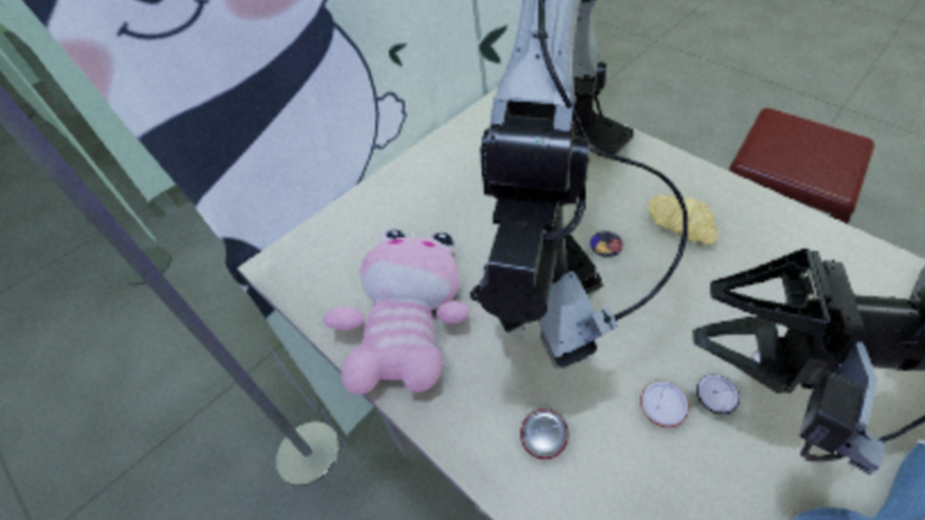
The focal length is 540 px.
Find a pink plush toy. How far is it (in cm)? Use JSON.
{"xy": [408, 347], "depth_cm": 58.8}
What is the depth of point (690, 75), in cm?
229.8
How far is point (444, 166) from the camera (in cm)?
86.5
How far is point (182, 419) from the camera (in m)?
1.346
